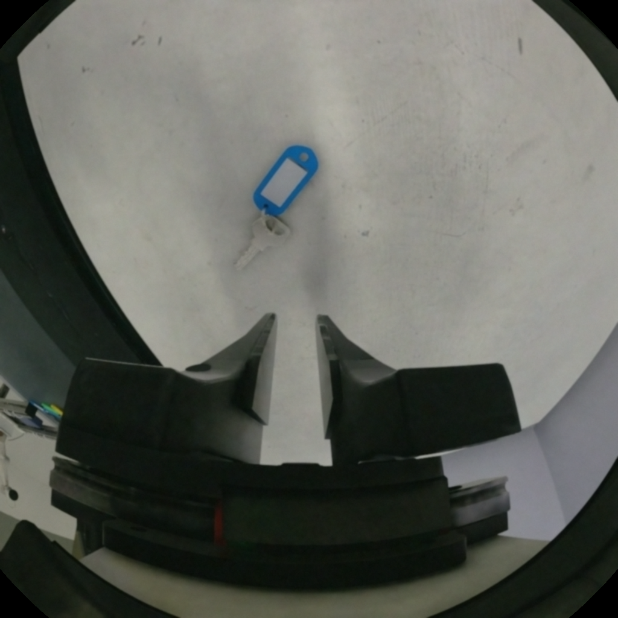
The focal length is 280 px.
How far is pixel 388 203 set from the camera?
16.9 centimetres

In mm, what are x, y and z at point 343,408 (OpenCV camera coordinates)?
(11, 31, 84)

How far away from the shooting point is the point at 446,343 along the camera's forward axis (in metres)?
0.265

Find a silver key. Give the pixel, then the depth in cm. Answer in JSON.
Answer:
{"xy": [258, 241], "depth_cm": 18.1}

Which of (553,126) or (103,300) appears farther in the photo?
(103,300)

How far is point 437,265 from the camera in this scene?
7.94 inches

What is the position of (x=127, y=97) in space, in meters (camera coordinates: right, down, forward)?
(-0.111, -0.130, 0.109)

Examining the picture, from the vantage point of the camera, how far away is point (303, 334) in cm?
24.6

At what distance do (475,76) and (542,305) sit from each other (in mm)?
246

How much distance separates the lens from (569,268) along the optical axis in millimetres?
202

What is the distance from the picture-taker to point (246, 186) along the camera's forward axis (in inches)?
6.26

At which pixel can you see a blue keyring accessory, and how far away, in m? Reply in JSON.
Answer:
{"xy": [293, 182], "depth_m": 0.155}

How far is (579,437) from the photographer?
1.206 ft

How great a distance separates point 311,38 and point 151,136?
4.36 inches

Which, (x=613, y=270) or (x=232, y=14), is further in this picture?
(x=613, y=270)

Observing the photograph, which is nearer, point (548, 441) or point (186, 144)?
point (186, 144)

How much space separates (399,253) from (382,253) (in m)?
0.014

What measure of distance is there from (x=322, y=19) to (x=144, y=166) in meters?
0.140

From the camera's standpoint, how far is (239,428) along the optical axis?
0.246 feet
